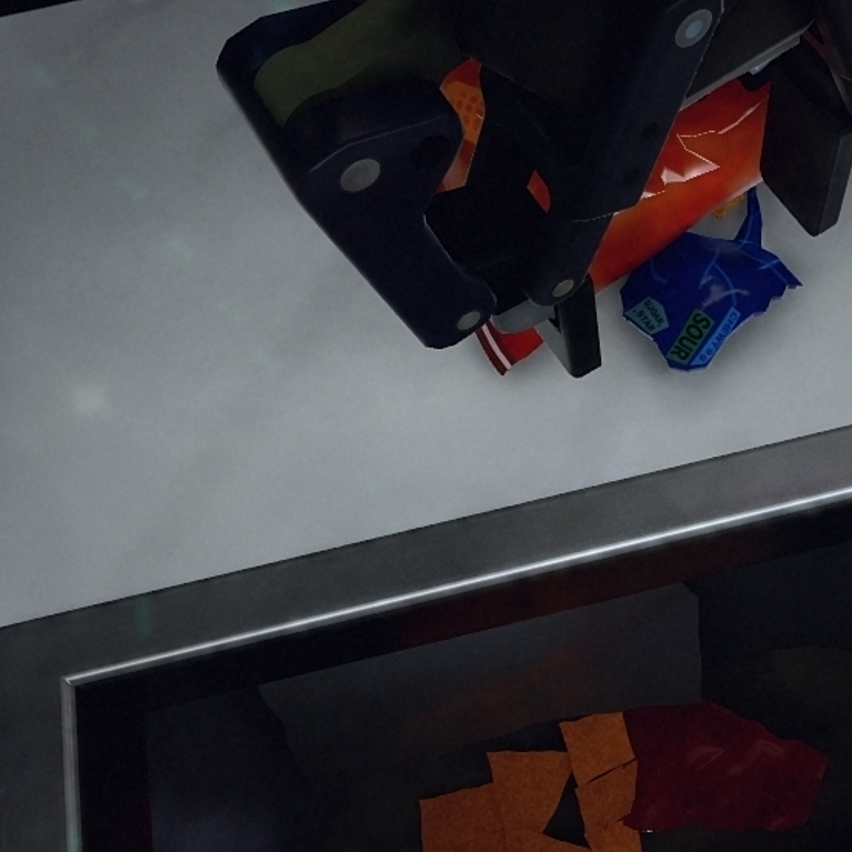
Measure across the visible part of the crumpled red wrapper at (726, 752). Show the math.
Physical size ≈ 6.0 cm
Opposite edges: (726, 709), (726, 830)
Size in the image = 830 − 709 = 121 px
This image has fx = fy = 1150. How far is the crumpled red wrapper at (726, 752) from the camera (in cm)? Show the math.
Depth = focal length × physical size ÷ size in the image = 1150 × 6.0 ÷ 121 = 57.0 cm
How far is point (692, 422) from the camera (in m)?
0.302
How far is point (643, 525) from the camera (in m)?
0.290
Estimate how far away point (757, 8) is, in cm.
17.1
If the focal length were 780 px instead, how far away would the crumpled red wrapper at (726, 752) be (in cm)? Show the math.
Depth = focal length × physical size ÷ size in the image = 780 × 6.0 ÷ 121 = 38.7 cm
